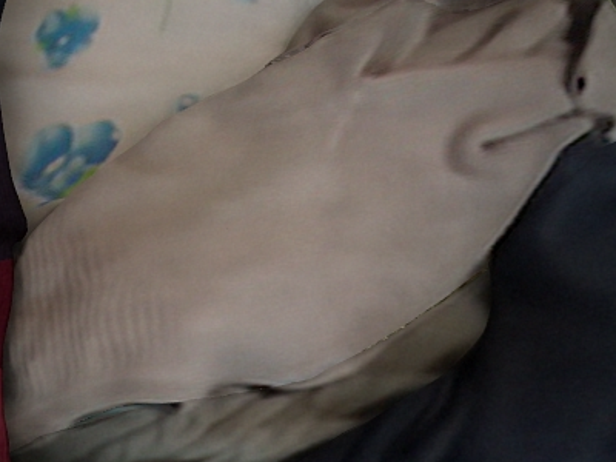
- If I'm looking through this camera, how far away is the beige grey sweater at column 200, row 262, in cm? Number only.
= 85.1
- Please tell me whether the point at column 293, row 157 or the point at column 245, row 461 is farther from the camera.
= point at column 293, row 157
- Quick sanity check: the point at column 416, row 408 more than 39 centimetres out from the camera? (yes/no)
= Yes
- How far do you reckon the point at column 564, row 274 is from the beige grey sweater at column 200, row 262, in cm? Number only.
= 27.0
